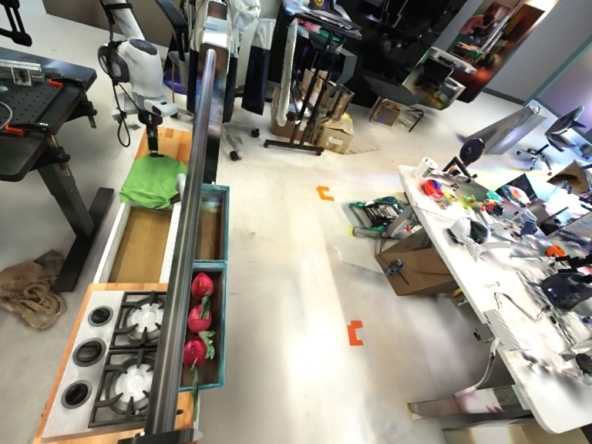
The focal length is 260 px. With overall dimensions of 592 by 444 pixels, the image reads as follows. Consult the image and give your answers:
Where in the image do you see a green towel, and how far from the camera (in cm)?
(160, 176), 95.2 cm

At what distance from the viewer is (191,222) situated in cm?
29.5

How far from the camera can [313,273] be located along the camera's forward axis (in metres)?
1.59

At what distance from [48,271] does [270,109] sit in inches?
84.93

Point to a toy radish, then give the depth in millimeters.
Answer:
(202, 325), 552 millimeters

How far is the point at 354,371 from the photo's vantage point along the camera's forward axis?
1.30 meters

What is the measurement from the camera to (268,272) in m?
1.50

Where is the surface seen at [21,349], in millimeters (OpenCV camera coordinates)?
(-1030, 479, 990)

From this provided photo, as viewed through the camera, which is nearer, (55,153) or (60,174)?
(55,153)

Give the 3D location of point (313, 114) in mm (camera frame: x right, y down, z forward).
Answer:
(133, -828, 2028)

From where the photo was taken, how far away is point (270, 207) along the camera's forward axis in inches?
71.35

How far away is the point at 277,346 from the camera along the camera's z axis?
50.01 inches

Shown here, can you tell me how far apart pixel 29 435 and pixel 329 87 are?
101.34 inches

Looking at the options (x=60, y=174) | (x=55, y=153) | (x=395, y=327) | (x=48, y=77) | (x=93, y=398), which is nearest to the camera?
(x=93, y=398)

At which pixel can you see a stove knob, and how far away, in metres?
(79, 391), 0.530 metres

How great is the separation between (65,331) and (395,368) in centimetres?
151.7

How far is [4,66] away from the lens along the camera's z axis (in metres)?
0.81

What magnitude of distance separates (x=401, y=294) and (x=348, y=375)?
0.63 metres

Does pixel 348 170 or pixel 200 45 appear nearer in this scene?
pixel 200 45

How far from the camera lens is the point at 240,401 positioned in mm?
1093
